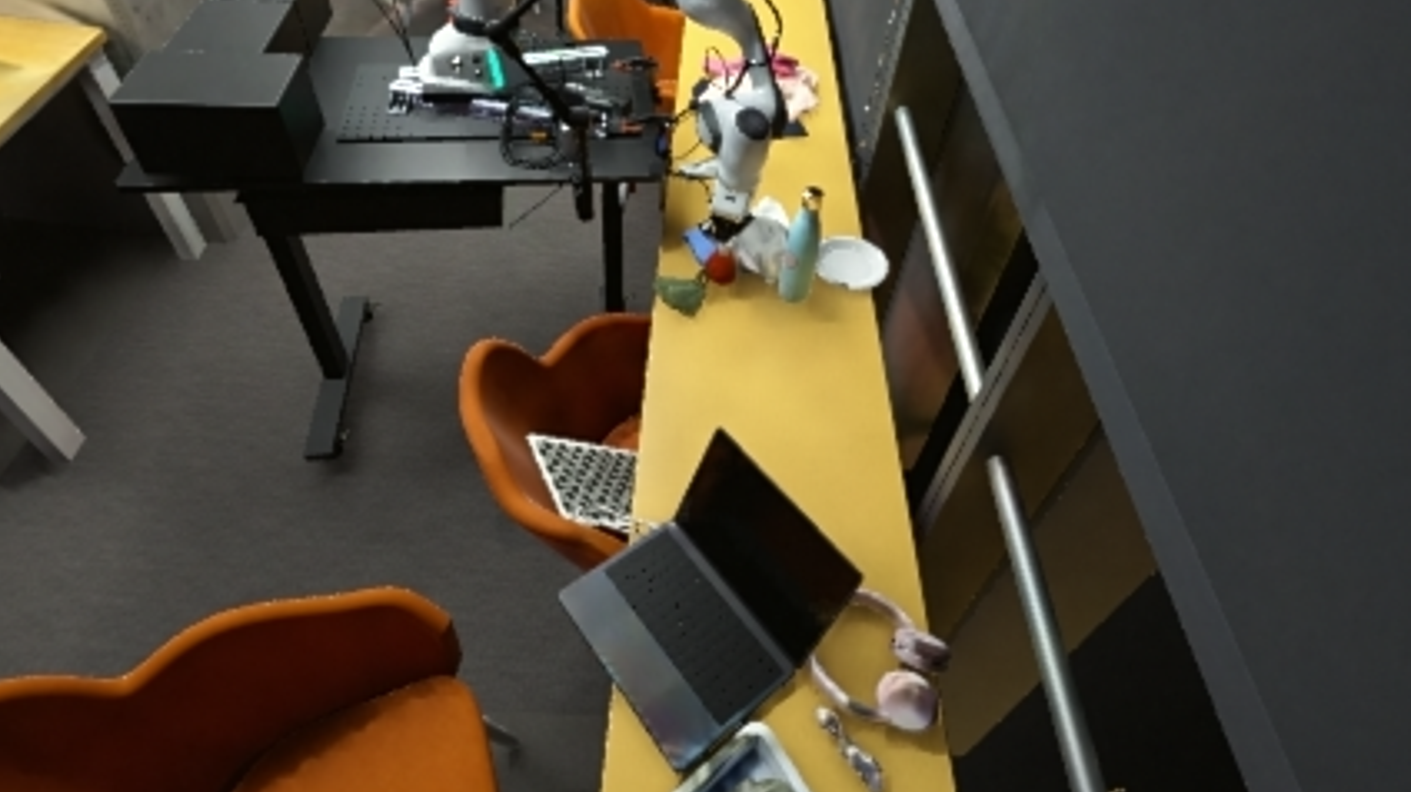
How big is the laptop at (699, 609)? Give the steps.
Real span: about 34.6 cm
Edges: (619, 690), (800, 509)
Span in pixels = sqrt((800 - 619)^2 + (690 - 509)^2) = 256 px
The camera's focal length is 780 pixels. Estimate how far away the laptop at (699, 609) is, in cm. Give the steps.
Depth = focal length * real span / span in pixels = 780 * 34.6 / 256 = 105.4 cm
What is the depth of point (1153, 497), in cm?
69.6
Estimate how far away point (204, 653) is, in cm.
111.2
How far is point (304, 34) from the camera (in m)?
1.724
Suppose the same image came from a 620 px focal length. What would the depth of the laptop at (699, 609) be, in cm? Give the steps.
Depth = focal length * real span / span in pixels = 620 * 34.6 / 256 = 83.8 cm
